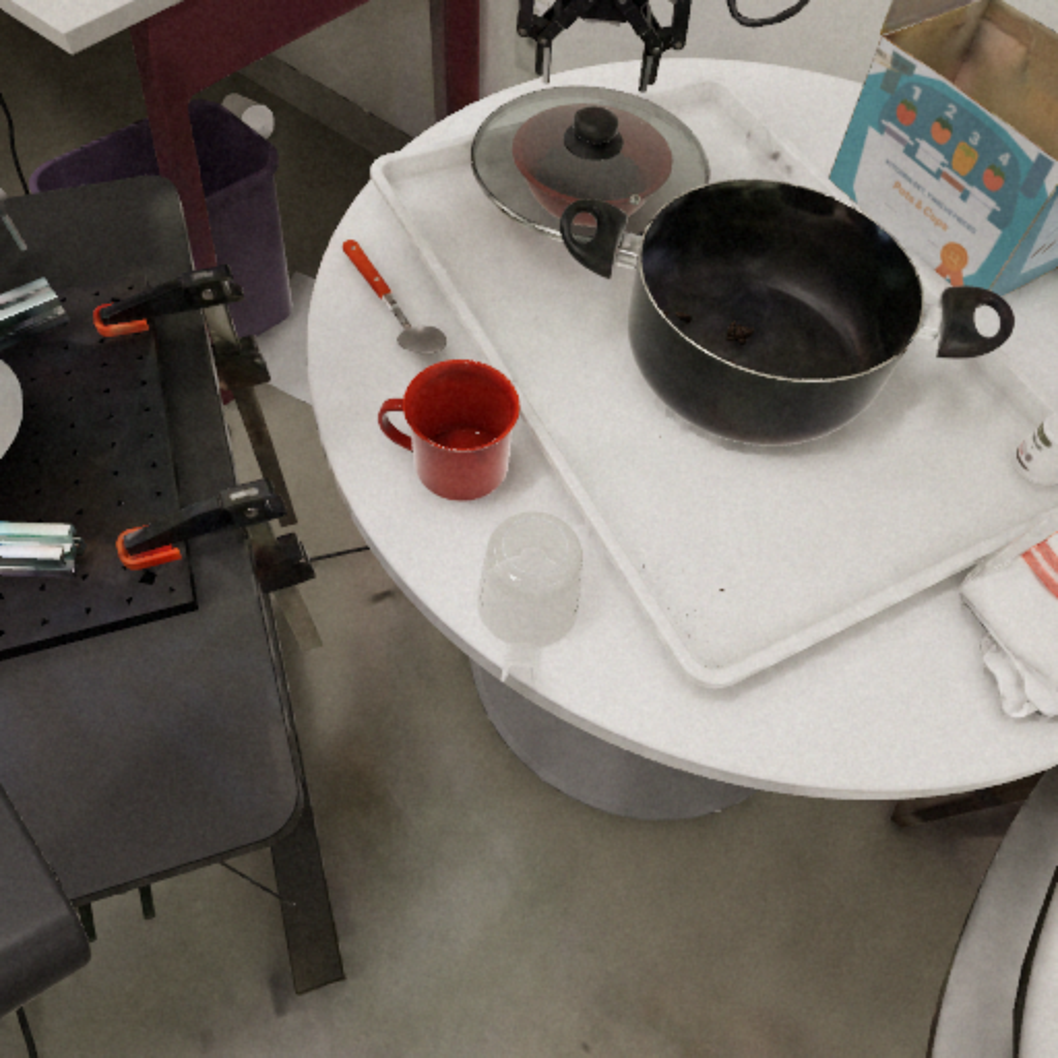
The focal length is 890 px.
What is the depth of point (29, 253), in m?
0.730
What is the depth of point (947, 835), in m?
1.370
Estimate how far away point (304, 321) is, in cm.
184.6
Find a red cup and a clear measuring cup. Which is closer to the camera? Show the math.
Red cup: pixel (459, 418), depth ≈ 76.5 cm
Clear measuring cup: pixel (527, 542), depth ≈ 62.7 cm
Depths: 62.7 < 76.5
Closer to the camera: clear measuring cup
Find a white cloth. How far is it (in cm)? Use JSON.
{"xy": [1017, 691], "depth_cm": 66.8}
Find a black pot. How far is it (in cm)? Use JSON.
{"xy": [844, 327], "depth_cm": 85.9}
